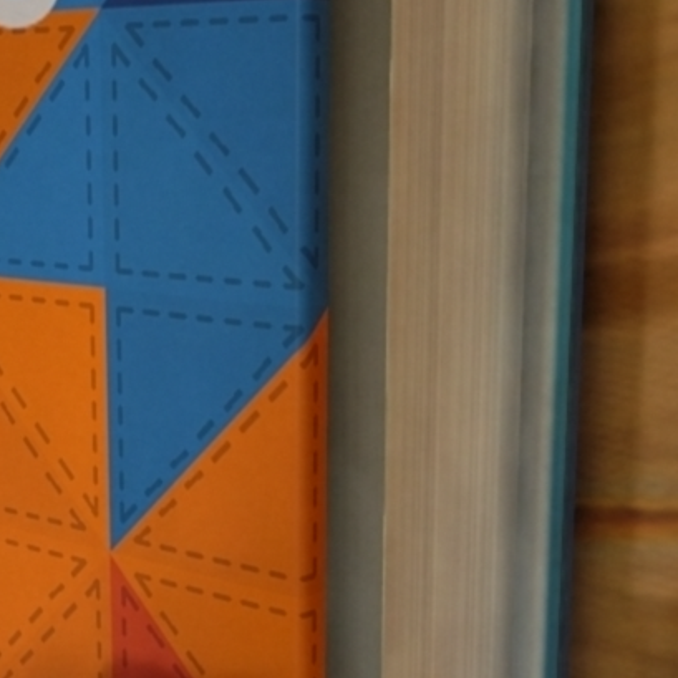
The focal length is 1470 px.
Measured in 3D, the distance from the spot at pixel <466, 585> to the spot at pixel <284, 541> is 42 millimeters.
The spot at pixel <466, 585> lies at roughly 136 millimeters from the camera.
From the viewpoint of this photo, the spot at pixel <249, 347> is 98 millimeters away.
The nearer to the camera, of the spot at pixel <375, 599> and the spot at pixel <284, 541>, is the spot at pixel <284, 541>.
